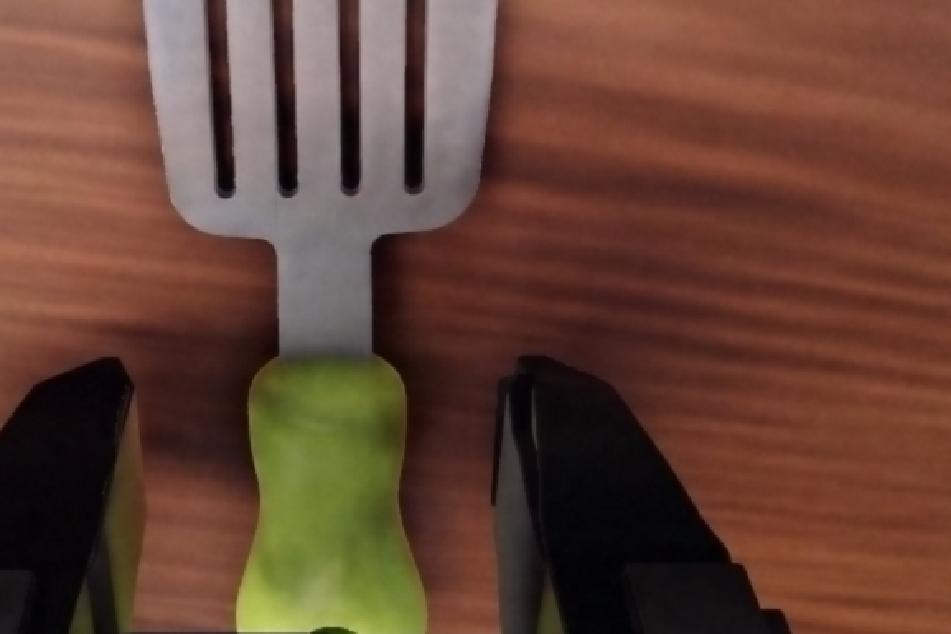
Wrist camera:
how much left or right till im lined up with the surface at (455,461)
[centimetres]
1.8 cm to the right
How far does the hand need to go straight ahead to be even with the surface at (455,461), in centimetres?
0.8 cm
